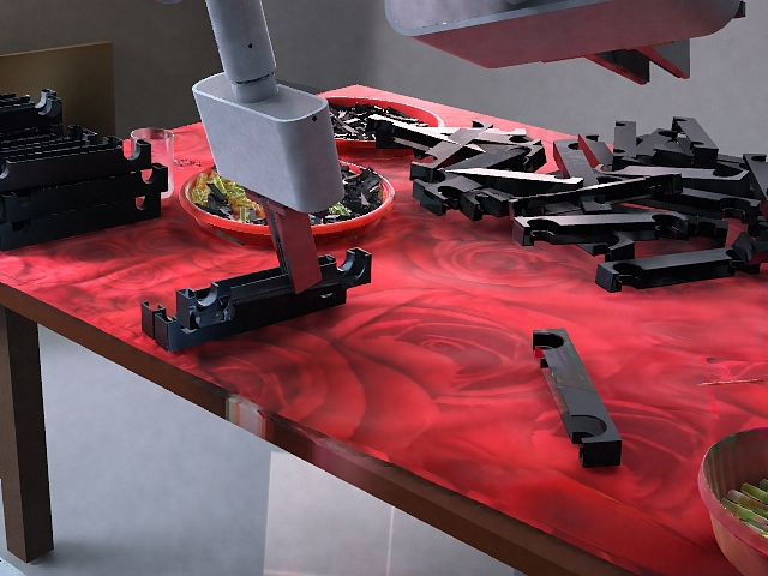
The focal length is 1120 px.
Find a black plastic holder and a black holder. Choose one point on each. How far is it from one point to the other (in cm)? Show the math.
Black plastic holder: at (244, 298), depth ≈ 98.3 cm
Black holder: at (557, 369), depth ≈ 95.3 cm
Offset in the image plane ≈ 27.6 cm
Depth offset = 98.3 − 95.3 = 3.0 cm
Straight-line distance = √(offset in the image plane² + depth offset²) = √(27.6² + 3.0²) = 27.8 cm
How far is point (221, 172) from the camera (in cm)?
99.6
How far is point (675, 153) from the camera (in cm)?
148.1
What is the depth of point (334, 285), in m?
1.04
